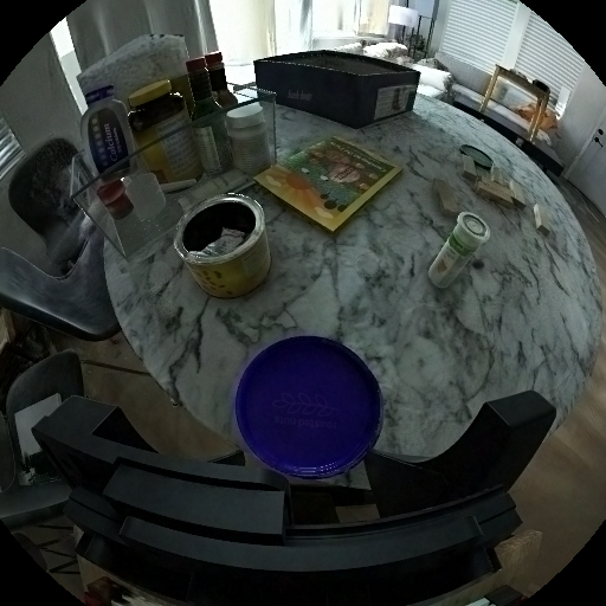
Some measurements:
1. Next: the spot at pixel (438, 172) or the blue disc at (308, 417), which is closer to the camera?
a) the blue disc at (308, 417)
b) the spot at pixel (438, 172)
a
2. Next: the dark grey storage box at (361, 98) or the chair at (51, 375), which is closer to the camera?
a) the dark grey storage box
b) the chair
a
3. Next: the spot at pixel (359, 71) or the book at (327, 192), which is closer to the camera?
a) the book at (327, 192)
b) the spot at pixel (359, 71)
a
